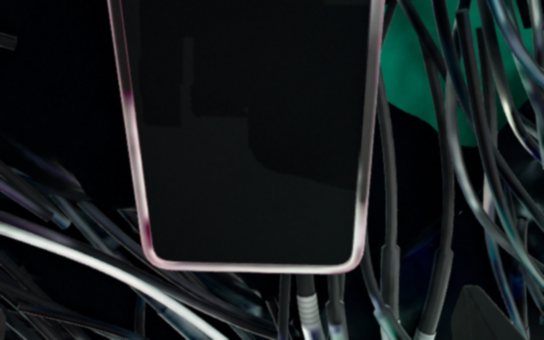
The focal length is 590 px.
farther of the point at column 37, row 127 and the point at column 281, row 46 - The point at column 37, row 127.
the point at column 39, row 164 depth value - 21.4cm.
depth of the point at column 307, row 34 - 16.5cm.
the point at column 248, row 315 distance to camera - 26.0cm.
